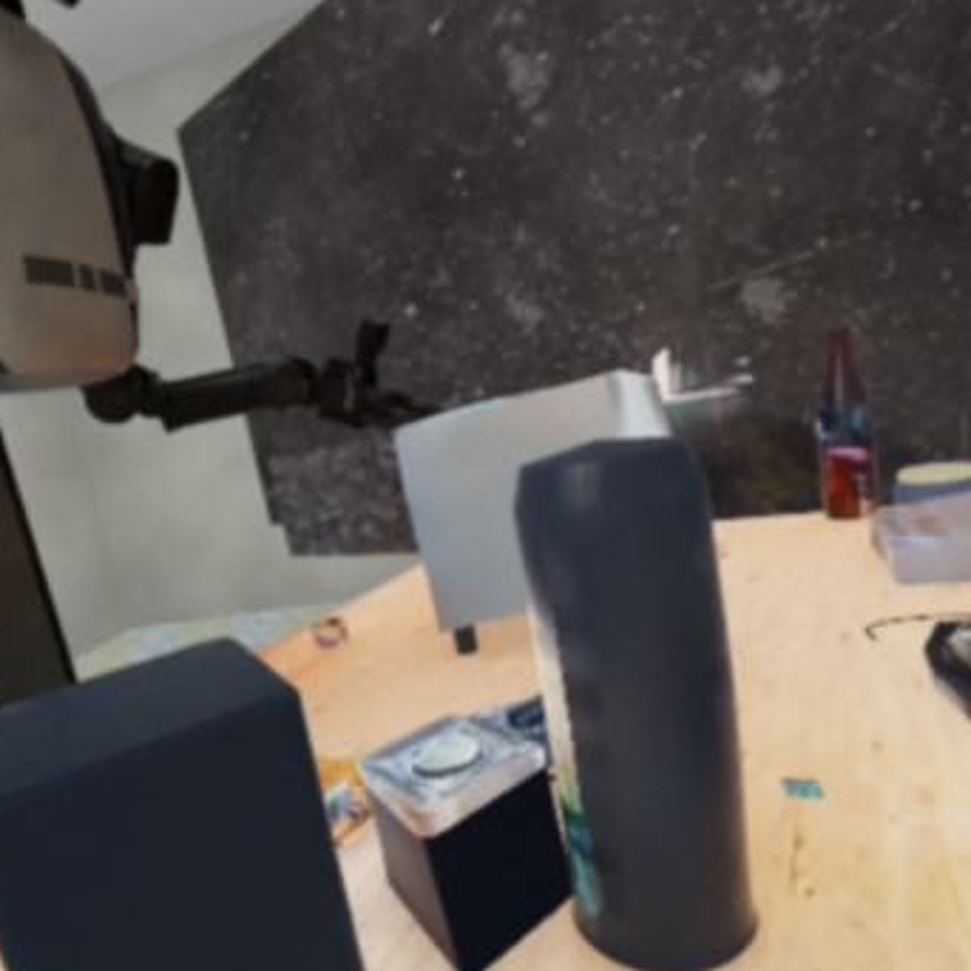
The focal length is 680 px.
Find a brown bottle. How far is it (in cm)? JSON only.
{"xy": [841, 427], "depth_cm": 83.0}
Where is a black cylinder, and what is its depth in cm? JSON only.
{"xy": [603, 643], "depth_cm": 23.7}
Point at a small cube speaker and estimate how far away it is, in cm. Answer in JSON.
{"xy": [467, 787], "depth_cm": 29.4}
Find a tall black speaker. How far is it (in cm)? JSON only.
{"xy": [239, 941], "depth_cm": 15.0}
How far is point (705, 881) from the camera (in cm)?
25.0
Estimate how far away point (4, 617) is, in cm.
81.0
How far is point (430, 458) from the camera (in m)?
0.62
